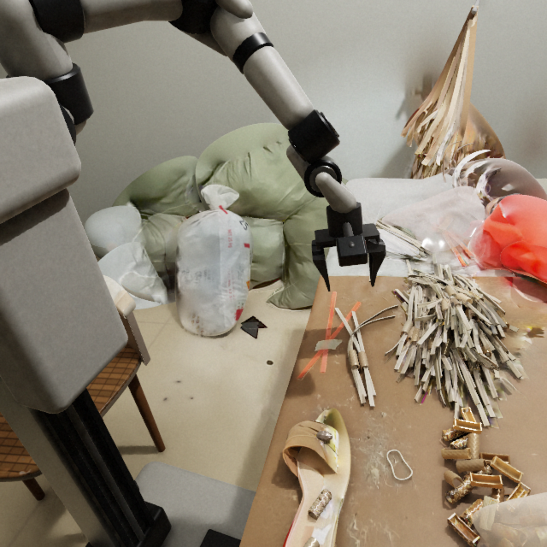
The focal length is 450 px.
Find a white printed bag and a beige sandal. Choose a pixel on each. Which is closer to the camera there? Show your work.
White printed bag: pixel (213, 291), depth ≈ 195.4 cm
Beige sandal: pixel (327, 464), depth ≈ 58.6 cm
Depths: 58.6 < 195.4
Closer to the camera: beige sandal
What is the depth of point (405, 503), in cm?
55.8
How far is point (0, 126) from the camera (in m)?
0.471
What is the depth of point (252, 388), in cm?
172.5
